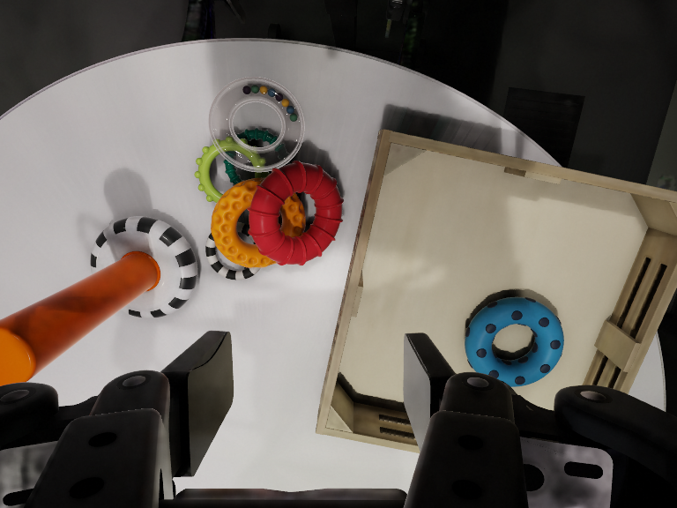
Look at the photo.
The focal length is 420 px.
is the orange post at pixel <152, 263> behind the red ring at pixel <264, 205> depth-wise
Answer yes or no.
Yes

What depth does the camera see the lime green ring at pixel <200, 161> at in centimetres?
The lime green ring at pixel <200, 161> sits about 37.9 cm away.

Tell me if the spot at pixel <278, 321> is beyond 25 cm from the camera. Answer yes or no.
Yes

I need to know which is nearer the camera, the spot at pixel <255, 283> or the clear ring at pixel <253, 156>.
Going with the clear ring at pixel <253, 156>.

